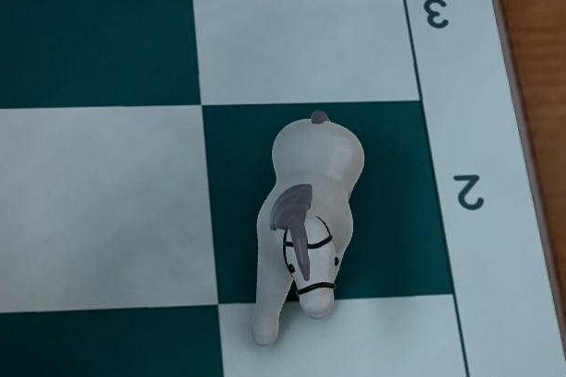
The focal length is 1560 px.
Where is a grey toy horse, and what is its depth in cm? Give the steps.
Position in the image: (310, 182)
Endpoints: (257, 223), (350, 238)
Size in the image = √((350 − 257)² + (238 − 223)²) = 94 px
Physical size ≈ 2.1 cm
Depth = focal length × physical size / size in the image = 1560 × 2.1 / 94 = 34.9 cm
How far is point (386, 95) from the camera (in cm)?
40.8
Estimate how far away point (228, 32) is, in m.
0.413
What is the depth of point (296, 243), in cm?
32.0
